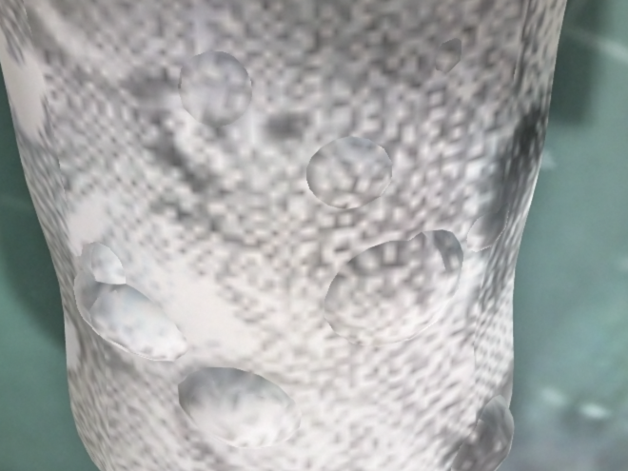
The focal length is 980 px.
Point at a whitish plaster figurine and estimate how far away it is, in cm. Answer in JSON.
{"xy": [179, 29], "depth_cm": 6.0}
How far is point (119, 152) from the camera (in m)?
0.07
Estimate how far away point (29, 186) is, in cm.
8.0
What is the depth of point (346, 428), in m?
0.08
